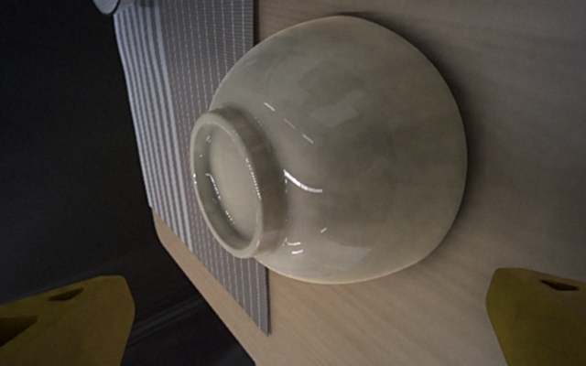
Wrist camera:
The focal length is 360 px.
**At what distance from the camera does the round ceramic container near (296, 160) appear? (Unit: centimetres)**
roughly 11.4 cm

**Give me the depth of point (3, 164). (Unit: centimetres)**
roughly 108.3 cm

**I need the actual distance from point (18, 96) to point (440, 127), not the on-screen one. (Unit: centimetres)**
roughly 129.3 cm

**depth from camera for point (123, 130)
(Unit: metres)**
roughly 1.248 m

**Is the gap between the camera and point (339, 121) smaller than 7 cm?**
no

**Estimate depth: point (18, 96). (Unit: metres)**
roughly 1.061 m

